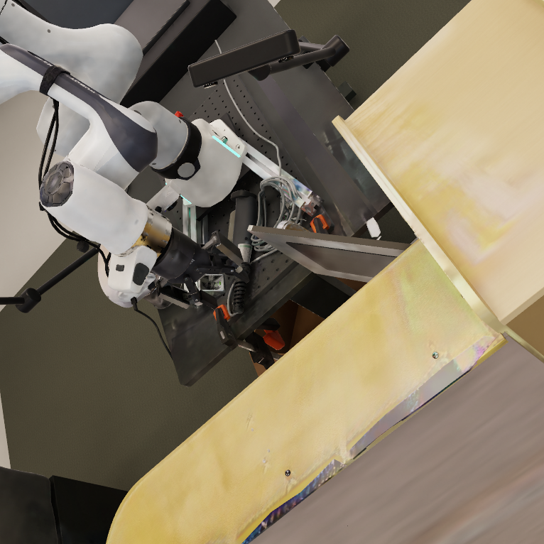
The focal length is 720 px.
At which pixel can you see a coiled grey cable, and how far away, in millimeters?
[264,182], 1407 millimeters

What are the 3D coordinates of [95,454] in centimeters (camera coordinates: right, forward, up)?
(-64.4, 262.1, -66.7)

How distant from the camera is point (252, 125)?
1581 mm

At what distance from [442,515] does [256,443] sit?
0.310 meters

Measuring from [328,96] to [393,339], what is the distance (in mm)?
797

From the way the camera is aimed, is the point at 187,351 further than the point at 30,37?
Yes

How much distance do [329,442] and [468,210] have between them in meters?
0.300

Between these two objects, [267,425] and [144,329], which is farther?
[144,329]

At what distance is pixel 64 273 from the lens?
158.1cm

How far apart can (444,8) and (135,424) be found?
5.775 feet

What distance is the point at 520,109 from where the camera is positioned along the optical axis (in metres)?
0.791

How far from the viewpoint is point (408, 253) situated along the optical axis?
83.9 centimetres

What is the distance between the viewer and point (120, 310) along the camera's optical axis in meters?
2.862

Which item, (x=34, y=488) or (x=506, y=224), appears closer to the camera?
(x=506, y=224)

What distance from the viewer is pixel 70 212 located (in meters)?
0.951

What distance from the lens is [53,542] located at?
1.917 meters

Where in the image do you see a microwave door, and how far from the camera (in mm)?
(351, 254), 967 mm

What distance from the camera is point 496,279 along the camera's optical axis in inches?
28.64

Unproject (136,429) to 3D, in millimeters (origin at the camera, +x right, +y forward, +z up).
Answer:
(-476, 2530, -554)
